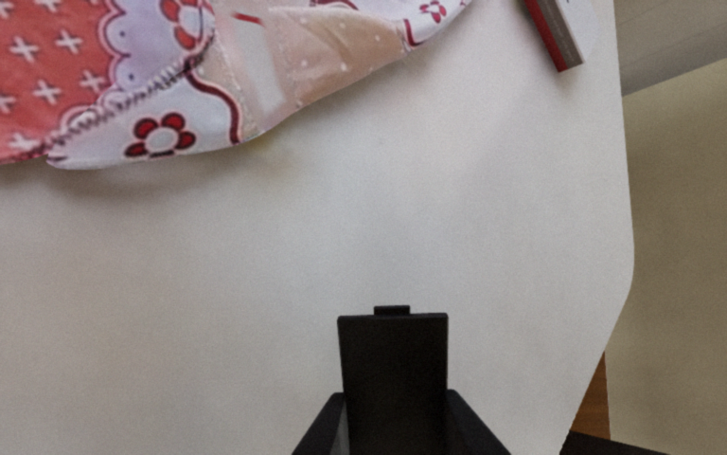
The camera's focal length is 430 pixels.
Quick one: lateral offset from the jaws to the small carton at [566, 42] in mm?
147 right

Going 200 millimeters along the direction the fingers point: short of the small carton still? Return a boolean.
True

